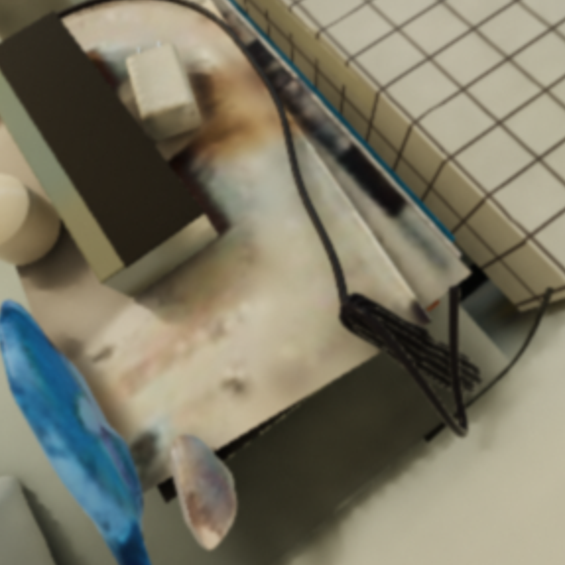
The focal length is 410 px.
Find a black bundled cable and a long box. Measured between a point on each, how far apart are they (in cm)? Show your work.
Black bundled cable: pixel (441, 371), depth ~ 21.0 cm
Long box: pixel (125, 219), depth ~ 19.8 cm
Offset across the image ~ 17.5 cm
Depth offset = 21.0 - 19.8 = 1.2 cm
Total distance = sqrt(offset across the image**2 + depth offset**2) = sqrt(17.5**2 + 1.2**2) = 17.5 cm
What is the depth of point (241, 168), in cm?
24.2
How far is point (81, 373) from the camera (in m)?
0.21
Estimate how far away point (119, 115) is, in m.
0.22
